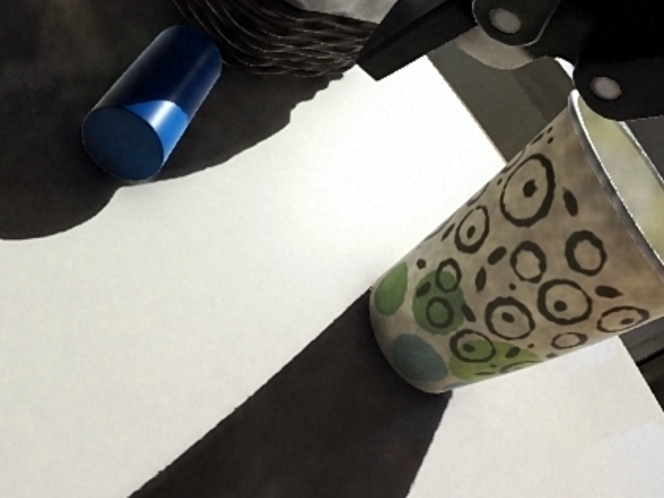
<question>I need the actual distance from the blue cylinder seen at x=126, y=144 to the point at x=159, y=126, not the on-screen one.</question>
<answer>0.5 inches</answer>
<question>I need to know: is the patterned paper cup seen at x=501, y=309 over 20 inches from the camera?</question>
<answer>no</answer>
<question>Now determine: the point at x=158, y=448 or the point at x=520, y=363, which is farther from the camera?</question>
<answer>the point at x=520, y=363</answer>
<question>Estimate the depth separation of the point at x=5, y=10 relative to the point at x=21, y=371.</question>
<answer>1.8 inches</answer>
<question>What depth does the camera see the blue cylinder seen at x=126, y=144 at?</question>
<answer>6.8 inches</answer>
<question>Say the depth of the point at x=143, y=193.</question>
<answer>7.5 inches</answer>
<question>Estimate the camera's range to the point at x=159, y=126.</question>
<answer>6.7 inches</answer>
